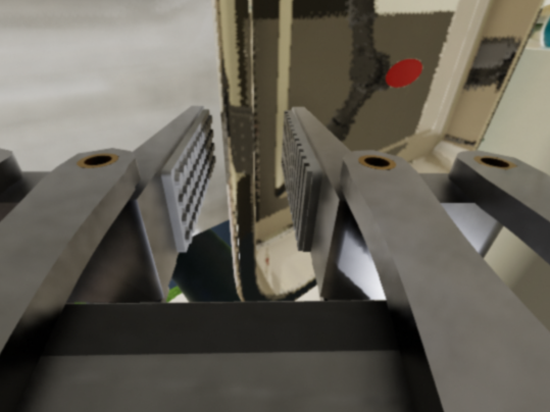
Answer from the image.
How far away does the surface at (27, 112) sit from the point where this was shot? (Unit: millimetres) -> 110 mm
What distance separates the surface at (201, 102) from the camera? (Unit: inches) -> 6.2 in
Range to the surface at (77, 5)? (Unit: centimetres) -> 15.7 cm
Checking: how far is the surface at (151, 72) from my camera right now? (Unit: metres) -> 0.140 m
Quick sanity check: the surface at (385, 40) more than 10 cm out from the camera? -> Yes
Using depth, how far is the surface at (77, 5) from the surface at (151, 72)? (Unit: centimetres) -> 7.4 cm
